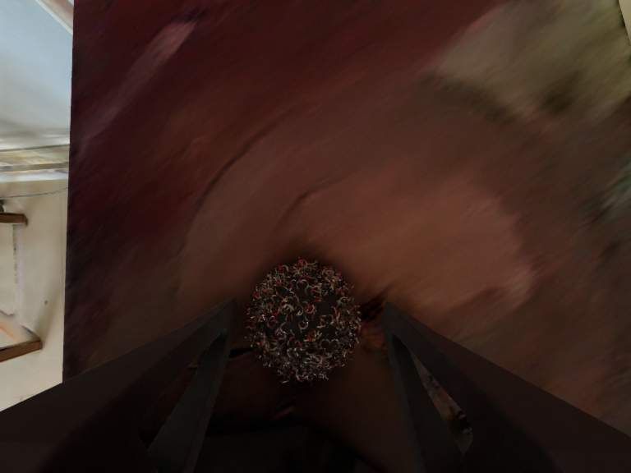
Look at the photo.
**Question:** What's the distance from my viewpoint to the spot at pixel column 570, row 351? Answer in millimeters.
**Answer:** The depth is 128 mm.

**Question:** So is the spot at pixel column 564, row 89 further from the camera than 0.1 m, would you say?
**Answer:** yes

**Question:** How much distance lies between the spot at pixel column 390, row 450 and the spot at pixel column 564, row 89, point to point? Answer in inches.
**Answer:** Best guess: 9.4 in.

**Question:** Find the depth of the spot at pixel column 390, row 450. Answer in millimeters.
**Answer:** Estimated at 122 mm.

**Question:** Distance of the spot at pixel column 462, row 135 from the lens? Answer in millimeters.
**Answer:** 140 mm from the camera.

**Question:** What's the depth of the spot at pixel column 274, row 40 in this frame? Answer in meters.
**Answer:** Close to 0.145 m.

